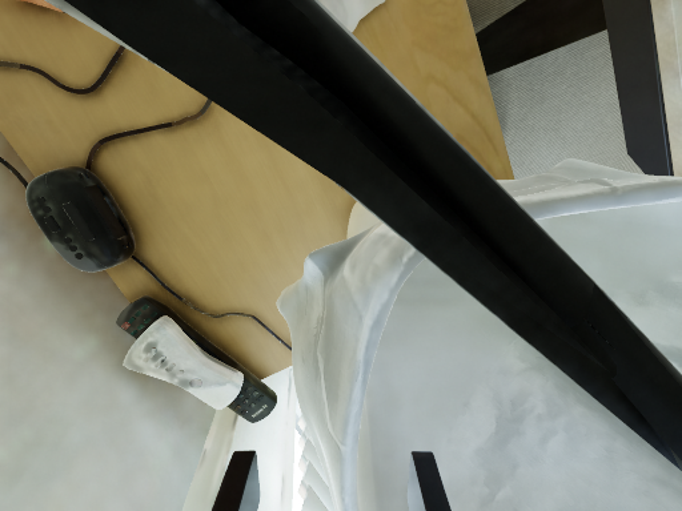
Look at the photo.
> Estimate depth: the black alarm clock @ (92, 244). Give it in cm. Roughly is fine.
33 centimetres
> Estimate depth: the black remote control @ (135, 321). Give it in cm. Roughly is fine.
38 centimetres
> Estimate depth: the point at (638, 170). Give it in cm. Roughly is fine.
122 centimetres
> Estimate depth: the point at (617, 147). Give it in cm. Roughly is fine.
118 centimetres
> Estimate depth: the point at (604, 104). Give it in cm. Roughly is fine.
113 centimetres
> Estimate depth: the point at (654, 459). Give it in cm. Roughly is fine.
22 centimetres
